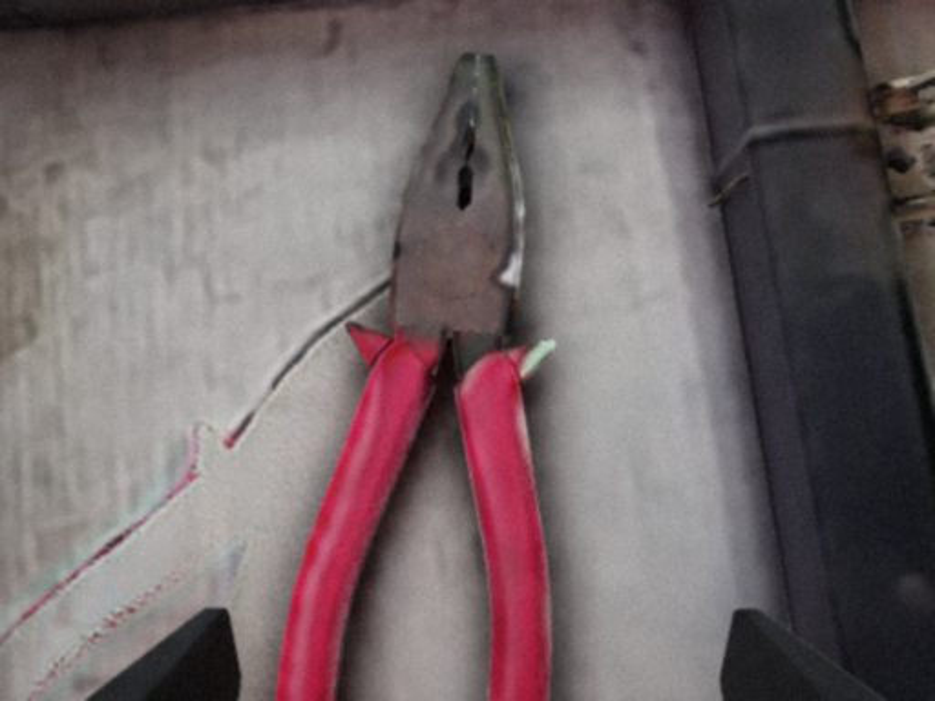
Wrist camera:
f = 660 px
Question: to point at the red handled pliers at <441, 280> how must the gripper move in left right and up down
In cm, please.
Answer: left: 0.7 and up: 2.8

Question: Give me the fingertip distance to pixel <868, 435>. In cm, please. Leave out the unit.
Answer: 8.9

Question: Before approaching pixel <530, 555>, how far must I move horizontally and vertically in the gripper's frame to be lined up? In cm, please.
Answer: right: 1.1 and down: 2.2

